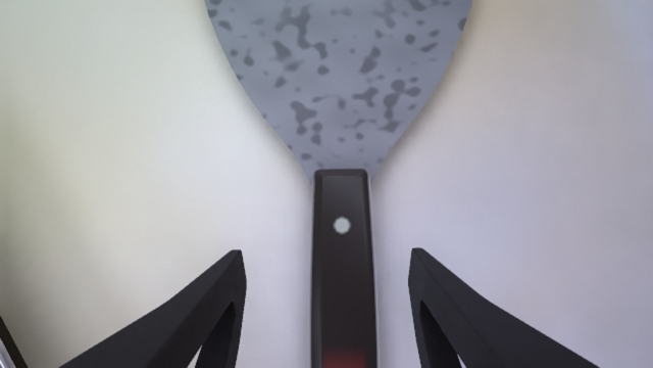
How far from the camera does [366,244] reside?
14.5 cm

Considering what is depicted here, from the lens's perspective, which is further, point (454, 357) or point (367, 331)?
point (367, 331)

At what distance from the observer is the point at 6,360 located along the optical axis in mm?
123

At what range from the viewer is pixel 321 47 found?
0.160 metres

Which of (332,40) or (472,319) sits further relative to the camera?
(332,40)

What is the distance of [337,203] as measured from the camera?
0.146 m

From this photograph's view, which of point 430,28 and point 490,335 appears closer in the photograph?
point 490,335

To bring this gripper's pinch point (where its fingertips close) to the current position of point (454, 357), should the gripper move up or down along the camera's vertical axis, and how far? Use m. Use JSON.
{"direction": "down", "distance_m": 0.019}

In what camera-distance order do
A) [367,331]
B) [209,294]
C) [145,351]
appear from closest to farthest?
[145,351], [209,294], [367,331]

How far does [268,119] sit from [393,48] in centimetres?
5.9

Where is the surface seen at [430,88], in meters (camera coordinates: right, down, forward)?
(0.042, -0.039, 0.157)

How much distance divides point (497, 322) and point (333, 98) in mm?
110

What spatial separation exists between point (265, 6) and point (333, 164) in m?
0.072

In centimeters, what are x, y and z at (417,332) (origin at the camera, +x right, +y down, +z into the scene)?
(2.5, 4.0, 10.5)

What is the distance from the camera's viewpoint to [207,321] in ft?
0.272

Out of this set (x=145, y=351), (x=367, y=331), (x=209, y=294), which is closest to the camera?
(x=145, y=351)

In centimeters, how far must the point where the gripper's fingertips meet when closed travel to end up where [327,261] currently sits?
2.9

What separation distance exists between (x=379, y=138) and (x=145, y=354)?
11.6cm

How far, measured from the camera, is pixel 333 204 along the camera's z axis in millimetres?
146

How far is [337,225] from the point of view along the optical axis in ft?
0.476

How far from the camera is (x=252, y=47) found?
0.161 metres

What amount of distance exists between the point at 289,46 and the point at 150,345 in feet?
0.421

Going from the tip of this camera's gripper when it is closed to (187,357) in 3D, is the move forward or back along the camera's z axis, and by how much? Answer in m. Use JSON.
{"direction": "back", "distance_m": 0.042}

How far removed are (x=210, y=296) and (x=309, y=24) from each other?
0.395 ft

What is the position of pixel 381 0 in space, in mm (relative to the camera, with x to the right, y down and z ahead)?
(23, -76, 161)

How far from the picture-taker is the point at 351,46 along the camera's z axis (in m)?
0.160

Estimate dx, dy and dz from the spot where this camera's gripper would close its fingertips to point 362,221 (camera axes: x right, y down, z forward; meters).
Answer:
(0.013, -0.010, 0.030)
